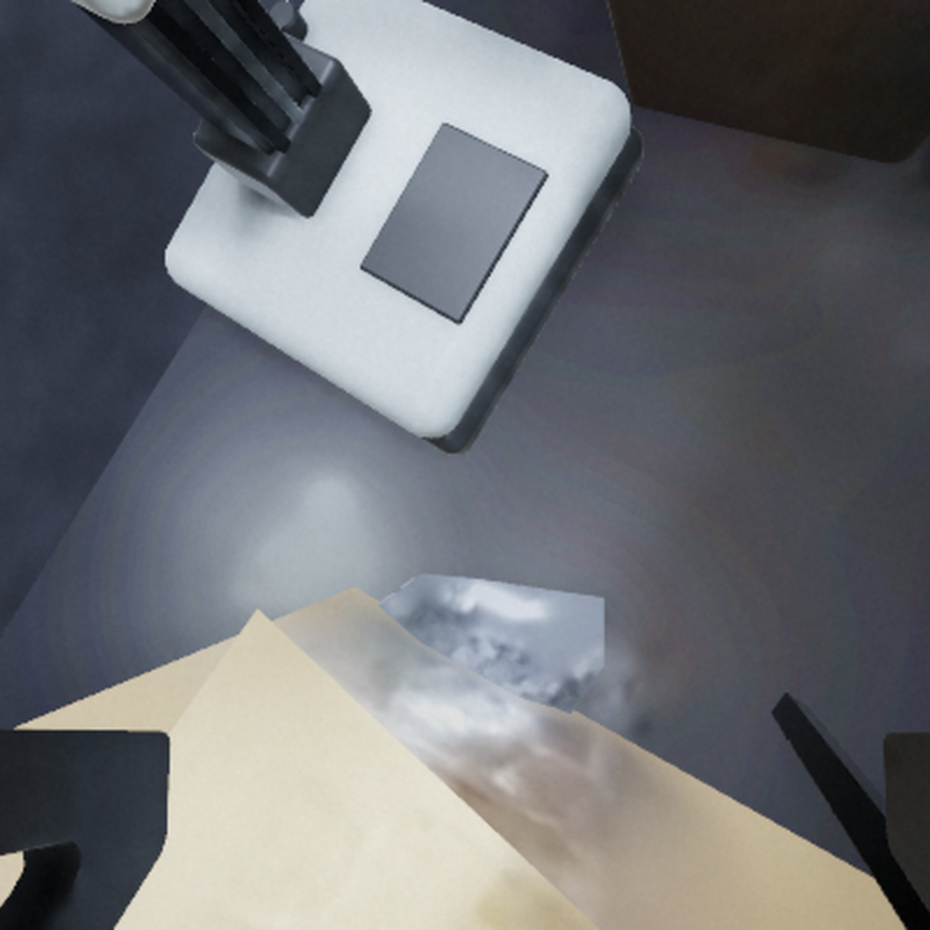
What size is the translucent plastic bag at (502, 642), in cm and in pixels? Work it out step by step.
Physical size ~ 26.8 cm
Edge pixels: (404, 628), (604, 658)
Size in pixels = sqrt((604 - 404)**2 + (658 - 628)**2) = 202 px
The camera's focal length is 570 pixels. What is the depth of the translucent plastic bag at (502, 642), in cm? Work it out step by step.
Depth = focal length * physical size / size in pixels = 570 * 26.8 / 202 = 75.6 cm
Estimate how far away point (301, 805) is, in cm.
26.9
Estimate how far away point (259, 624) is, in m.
0.290
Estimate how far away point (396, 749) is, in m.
0.271
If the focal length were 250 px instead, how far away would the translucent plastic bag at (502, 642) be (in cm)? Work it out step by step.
Depth = focal length * physical size / size in pixels = 250 * 26.8 / 202 = 33.2 cm
